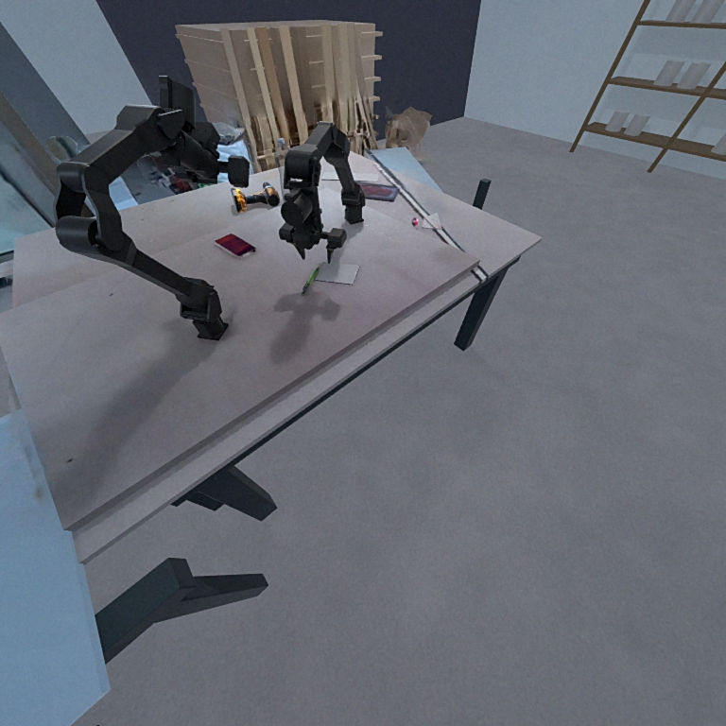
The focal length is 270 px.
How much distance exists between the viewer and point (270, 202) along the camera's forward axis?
4.219ft

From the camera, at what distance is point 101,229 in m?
0.43

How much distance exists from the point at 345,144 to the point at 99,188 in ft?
2.02

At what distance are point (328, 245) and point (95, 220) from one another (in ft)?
1.60

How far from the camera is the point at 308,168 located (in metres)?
0.63

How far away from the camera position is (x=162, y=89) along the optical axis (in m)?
0.53

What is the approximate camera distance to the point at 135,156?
0.48 m

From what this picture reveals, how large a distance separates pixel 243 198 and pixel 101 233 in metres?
0.99

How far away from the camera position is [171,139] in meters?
0.53

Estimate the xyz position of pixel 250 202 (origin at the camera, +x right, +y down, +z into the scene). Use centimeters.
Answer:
(-52.4, -74.9, 128.4)

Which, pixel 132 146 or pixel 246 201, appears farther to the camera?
pixel 246 201

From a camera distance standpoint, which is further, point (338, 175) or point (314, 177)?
point (338, 175)

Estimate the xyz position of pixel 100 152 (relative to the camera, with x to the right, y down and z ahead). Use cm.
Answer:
(-41.2, -33.1, 43.2)

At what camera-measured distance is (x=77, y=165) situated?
40.9 cm

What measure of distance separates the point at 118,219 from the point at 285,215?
0.32m

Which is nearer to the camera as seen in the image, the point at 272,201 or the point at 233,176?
the point at 233,176

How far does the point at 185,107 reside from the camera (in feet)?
1.82
